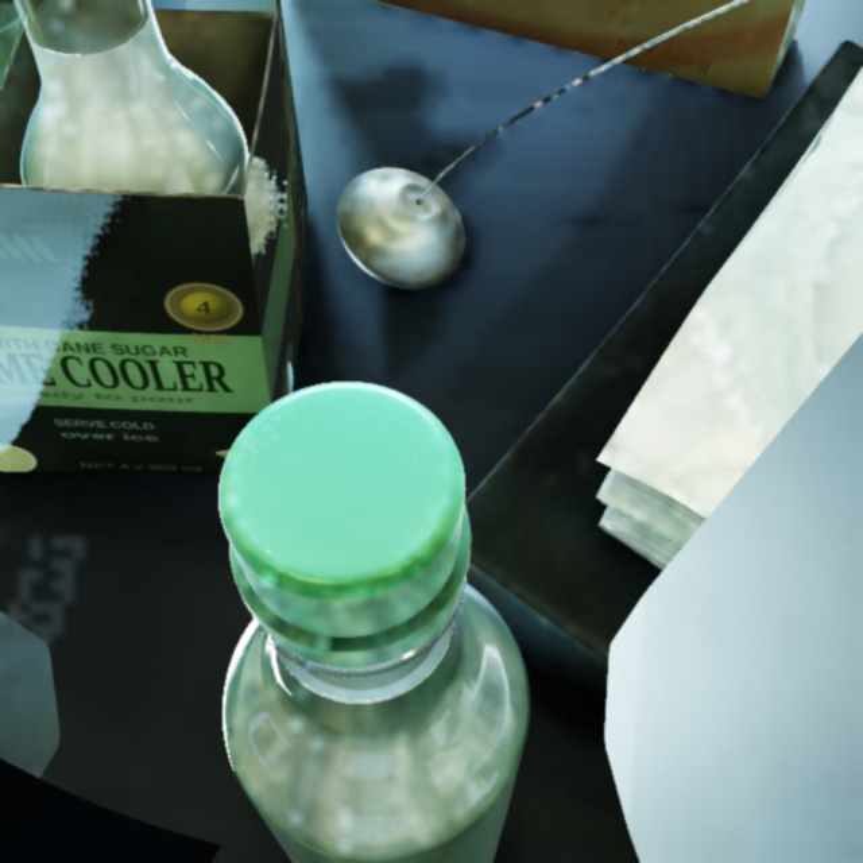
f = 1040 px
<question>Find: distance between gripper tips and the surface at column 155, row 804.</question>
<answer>16.3 cm</answer>
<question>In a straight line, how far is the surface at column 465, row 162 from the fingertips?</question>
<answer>28.1 cm</answer>
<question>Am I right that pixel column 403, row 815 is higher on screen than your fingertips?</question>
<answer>no</answer>
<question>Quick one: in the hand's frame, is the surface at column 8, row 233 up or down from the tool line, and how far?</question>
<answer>up 3.3 cm</answer>
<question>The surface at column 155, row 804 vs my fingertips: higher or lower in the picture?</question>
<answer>lower</answer>
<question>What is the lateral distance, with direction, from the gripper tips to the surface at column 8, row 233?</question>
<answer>left 7.4 cm</answer>
